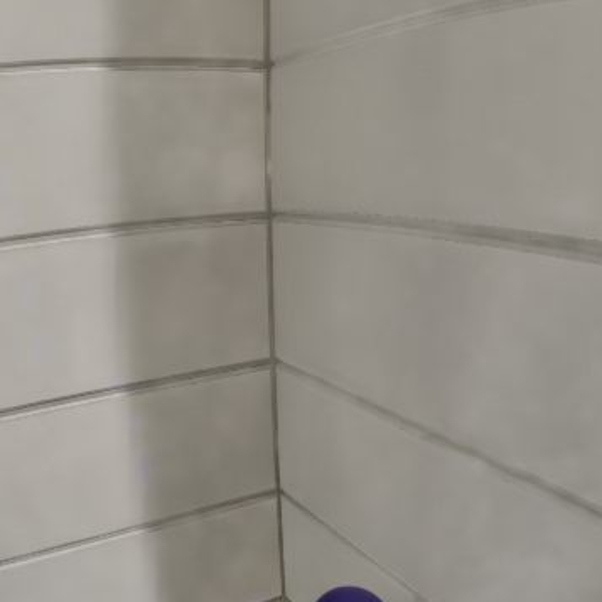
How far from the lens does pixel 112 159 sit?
0.275 m

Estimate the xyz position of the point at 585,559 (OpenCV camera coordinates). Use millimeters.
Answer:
(85, 75, 170)

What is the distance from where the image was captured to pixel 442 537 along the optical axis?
0.749ft

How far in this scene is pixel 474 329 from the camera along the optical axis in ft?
0.675

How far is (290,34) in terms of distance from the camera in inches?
11.18

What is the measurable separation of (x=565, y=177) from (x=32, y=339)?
0.220 m

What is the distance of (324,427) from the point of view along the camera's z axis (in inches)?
11.64

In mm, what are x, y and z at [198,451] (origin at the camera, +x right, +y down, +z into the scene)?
(-52, 74, 318)

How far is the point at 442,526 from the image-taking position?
228 mm

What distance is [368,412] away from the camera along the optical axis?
264 millimetres

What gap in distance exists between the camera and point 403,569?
252 millimetres

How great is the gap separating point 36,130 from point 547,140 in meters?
0.200

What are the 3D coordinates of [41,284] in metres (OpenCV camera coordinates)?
(-0.112, -0.010, 0.267)

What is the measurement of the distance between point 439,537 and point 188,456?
13.9 centimetres

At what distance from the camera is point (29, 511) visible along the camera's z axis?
276mm
